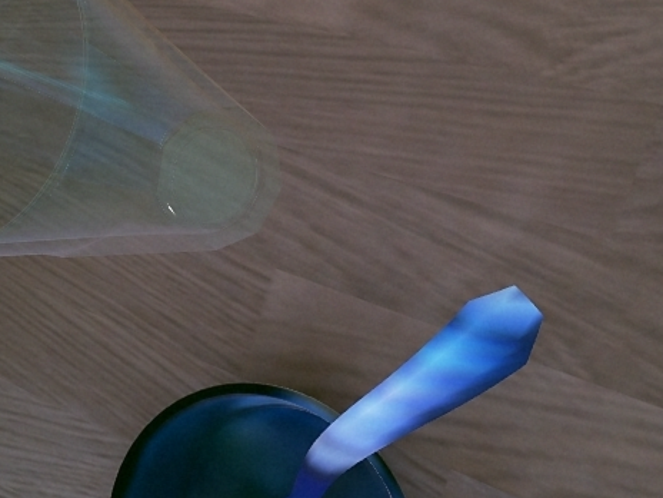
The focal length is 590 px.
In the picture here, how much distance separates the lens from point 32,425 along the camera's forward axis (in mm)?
287

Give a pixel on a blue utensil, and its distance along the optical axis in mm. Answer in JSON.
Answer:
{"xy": [445, 362], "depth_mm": 160}

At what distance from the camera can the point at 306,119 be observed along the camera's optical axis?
0.253 metres

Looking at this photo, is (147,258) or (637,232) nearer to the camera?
(637,232)

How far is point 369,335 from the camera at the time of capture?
0.786 ft

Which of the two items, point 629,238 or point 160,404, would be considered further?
point 160,404

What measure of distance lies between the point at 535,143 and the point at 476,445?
0.116 m

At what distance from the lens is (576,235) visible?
21.9cm

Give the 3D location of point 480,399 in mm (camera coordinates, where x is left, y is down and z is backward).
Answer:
(-57, 58, -225)

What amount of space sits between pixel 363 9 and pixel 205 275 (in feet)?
0.428

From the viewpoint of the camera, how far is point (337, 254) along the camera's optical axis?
246 millimetres

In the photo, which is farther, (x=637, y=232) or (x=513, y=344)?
(x=637, y=232)

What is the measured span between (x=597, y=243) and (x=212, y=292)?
0.157 metres

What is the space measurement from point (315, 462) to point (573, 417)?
9.6 cm

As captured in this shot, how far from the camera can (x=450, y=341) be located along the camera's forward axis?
15.7cm

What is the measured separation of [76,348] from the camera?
282mm

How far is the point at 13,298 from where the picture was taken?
29.5 cm

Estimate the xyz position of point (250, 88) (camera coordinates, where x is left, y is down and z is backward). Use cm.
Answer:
(3.5, -7.0, -26.2)
